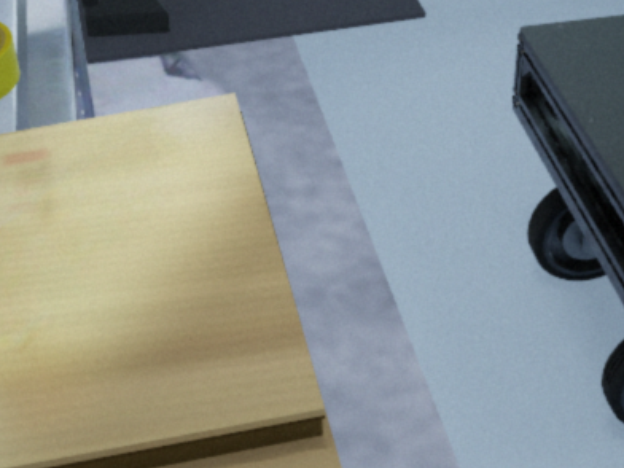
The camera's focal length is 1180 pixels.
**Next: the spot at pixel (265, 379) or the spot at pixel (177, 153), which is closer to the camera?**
The spot at pixel (265, 379) is in front.

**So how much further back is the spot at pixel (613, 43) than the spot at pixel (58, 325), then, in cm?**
Just about 125.2 cm.

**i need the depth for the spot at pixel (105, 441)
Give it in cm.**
The spot at pixel (105, 441) sits about 46.6 cm away.

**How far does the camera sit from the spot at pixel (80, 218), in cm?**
Roughly 59.3 cm.

